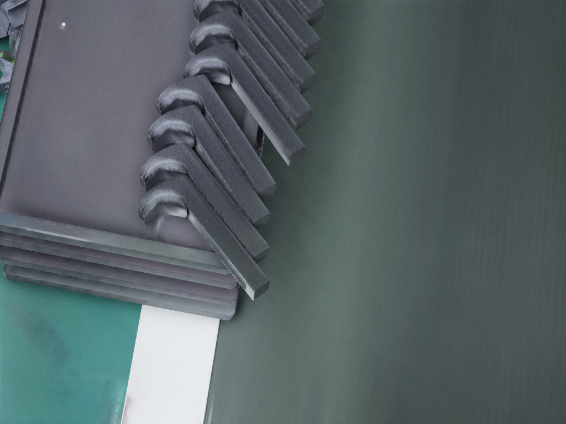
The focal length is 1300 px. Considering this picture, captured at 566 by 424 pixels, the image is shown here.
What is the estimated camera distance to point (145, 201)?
32.76 inches

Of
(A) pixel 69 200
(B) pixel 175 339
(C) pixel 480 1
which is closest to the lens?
(A) pixel 69 200

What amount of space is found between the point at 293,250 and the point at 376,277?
0.07 metres

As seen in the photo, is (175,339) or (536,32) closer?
(175,339)

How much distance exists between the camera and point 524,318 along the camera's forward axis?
39.15 inches

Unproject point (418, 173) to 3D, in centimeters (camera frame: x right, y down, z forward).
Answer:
(10.6, -3.0, 101.4)

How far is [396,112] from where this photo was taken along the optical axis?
3.364ft

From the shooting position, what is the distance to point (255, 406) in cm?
93.9

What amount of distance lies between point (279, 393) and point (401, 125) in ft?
0.77

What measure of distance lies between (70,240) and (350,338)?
23.9cm

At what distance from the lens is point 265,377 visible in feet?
3.10

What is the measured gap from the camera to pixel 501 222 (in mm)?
1014

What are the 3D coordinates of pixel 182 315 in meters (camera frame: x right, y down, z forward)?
(-0.073, 0.075, 0.944)

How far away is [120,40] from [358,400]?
1.022 feet

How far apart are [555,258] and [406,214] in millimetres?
122

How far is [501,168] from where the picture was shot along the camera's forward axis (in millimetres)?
1028

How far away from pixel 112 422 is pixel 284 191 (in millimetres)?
217

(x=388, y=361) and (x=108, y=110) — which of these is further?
(x=388, y=361)

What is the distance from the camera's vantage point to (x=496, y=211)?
101.6cm

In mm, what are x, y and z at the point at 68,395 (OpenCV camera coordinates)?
(-151, 129, 914)

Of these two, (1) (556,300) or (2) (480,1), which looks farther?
(2) (480,1)

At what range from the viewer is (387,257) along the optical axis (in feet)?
3.25

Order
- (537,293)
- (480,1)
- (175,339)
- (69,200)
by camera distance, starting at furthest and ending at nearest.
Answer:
(480,1) → (537,293) → (175,339) → (69,200)
